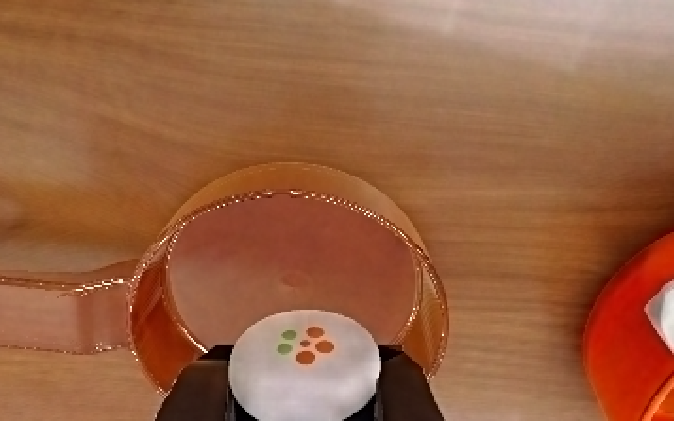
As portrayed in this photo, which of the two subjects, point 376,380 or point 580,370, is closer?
point 376,380

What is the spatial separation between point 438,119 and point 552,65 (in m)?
0.030

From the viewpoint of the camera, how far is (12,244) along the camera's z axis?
0.561 feet

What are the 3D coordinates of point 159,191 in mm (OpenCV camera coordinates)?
(-48, -5, 163)

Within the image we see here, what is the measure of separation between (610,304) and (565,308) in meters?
0.015

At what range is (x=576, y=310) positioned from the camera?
183mm

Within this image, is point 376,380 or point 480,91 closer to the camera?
point 376,380

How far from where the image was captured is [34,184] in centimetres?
16.2

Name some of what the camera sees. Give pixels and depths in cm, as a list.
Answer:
- reddish-brown pan (289, 253): 16.9 cm

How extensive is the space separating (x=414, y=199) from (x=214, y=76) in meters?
0.062

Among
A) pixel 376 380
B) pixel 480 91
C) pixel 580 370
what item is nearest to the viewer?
pixel 376 380

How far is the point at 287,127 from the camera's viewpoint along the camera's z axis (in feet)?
0.506

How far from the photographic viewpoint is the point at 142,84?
149mm

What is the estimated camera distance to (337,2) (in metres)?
0.139

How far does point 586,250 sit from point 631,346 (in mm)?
29

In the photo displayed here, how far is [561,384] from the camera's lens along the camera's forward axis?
0.646 ft

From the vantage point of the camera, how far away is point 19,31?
0.467 feet

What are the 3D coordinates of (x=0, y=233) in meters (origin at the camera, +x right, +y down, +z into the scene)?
(-0.094, 0.006, 0.169)
